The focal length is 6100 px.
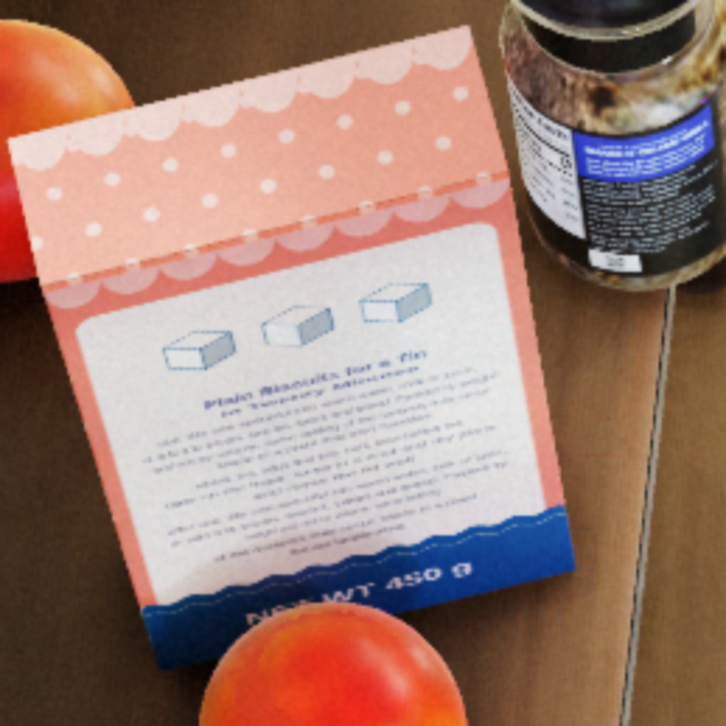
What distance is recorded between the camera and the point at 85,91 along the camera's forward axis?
1.361 meters

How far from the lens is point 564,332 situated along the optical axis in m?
1.373

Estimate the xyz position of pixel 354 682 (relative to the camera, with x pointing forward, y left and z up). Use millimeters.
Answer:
(1275, 2, -67)

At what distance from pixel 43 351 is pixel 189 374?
15.3 centimetres

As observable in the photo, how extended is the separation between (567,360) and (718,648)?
1.198 ft

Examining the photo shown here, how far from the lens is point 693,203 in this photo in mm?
1347

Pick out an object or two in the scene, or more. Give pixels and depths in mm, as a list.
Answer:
- seasoning jar (651, 180): 1332 mm

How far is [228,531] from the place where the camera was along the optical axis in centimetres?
129.5

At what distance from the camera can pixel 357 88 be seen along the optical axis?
1.215m

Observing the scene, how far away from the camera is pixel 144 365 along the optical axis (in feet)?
4.041

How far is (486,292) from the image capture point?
1236 mm

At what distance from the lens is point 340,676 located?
1276 millimetres

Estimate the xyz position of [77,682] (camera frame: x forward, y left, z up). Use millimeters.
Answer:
(1343, 63, -70)
